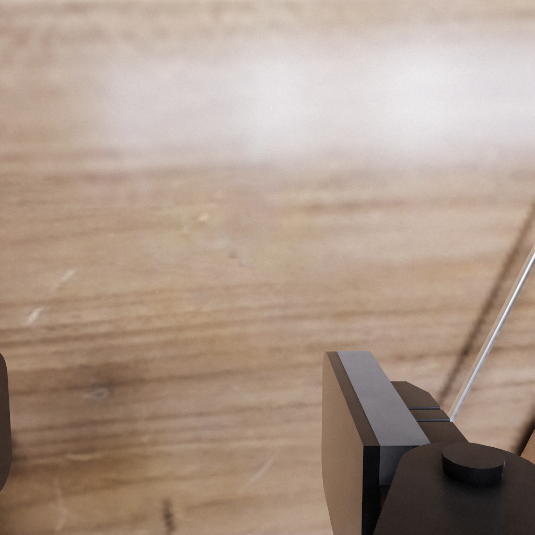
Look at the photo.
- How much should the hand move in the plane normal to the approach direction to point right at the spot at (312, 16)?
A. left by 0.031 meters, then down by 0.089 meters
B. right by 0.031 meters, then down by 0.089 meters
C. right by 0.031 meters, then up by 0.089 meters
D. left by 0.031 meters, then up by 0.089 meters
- C
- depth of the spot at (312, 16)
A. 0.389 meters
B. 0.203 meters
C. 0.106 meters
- B
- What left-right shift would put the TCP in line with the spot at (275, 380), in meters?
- right by 0.019 meters
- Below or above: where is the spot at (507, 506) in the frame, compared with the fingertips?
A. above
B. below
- B
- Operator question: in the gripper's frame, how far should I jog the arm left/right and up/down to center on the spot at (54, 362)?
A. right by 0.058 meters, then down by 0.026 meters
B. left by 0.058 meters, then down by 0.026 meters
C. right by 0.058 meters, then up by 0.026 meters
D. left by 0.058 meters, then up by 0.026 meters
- B
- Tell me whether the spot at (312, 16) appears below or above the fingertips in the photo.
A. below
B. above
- B
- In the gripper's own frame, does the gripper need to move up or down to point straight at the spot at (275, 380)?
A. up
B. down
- B
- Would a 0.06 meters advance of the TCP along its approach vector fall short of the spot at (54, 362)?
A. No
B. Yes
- B
